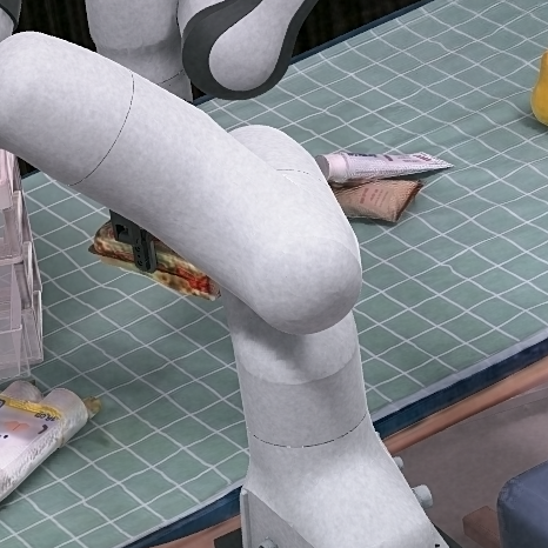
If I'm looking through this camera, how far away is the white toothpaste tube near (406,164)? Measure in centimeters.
328cm
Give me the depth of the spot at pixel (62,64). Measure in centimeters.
240cm
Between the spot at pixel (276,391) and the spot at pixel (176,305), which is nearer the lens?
the spot at pixel (276,391)
